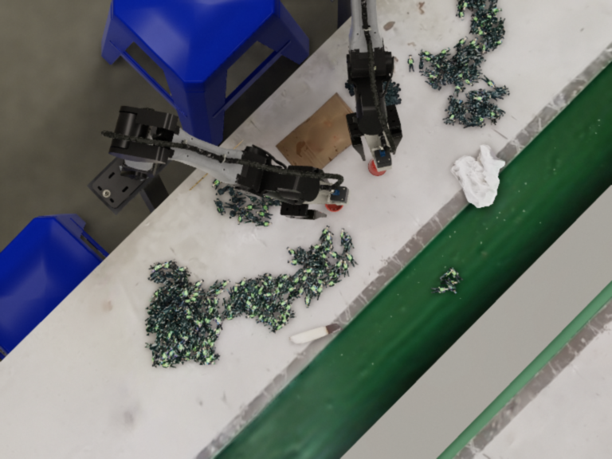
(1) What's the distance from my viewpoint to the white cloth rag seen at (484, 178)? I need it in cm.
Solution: 453 centimeters.
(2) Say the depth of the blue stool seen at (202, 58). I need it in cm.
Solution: 488 centimeters.
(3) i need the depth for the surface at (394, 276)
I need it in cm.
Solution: 453 centimeters.
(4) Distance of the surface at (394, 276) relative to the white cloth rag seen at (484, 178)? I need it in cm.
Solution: 27 centimeters.
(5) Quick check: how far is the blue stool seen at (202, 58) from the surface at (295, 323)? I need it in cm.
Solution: 70 centimeters.
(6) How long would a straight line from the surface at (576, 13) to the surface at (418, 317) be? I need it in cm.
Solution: 70 centimeters.
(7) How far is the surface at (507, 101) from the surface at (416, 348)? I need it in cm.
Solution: 54 centimeters.
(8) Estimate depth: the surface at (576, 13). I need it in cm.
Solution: 460 centimeters.
